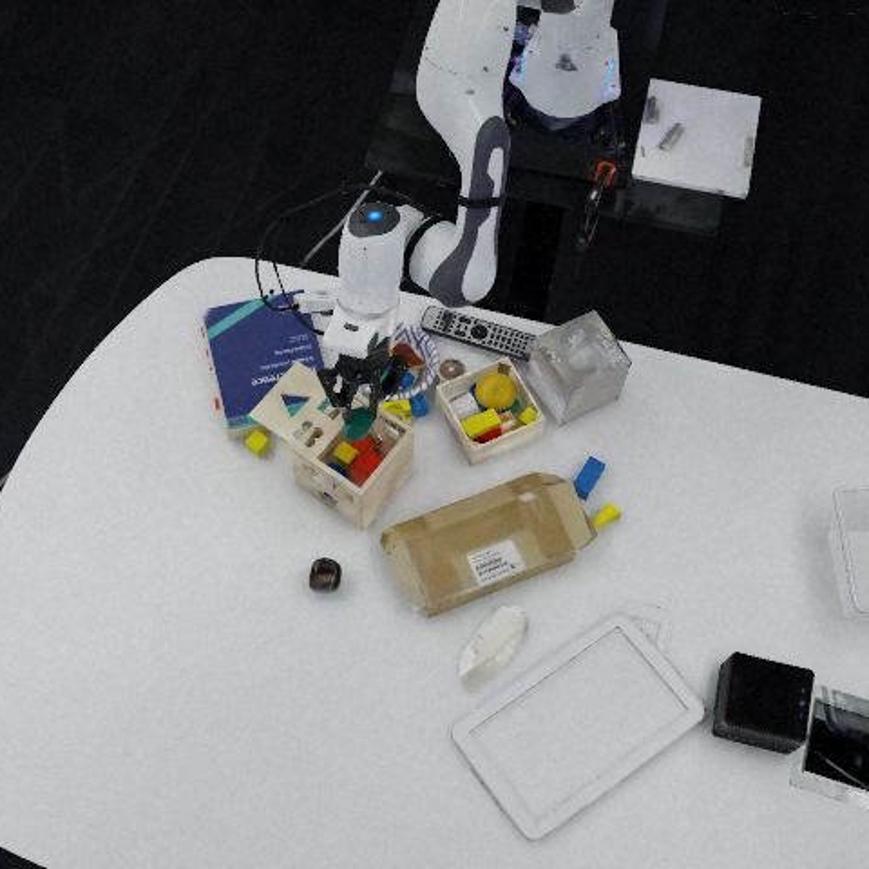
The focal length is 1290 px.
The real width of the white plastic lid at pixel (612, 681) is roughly 0.20 meters.
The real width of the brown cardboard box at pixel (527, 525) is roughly 0.15 meters.
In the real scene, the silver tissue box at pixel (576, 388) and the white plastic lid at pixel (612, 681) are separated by 0.45 meters, point to point.
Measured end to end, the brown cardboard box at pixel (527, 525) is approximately 0.31 meters.
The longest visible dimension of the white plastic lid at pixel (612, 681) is 0.34 meters.
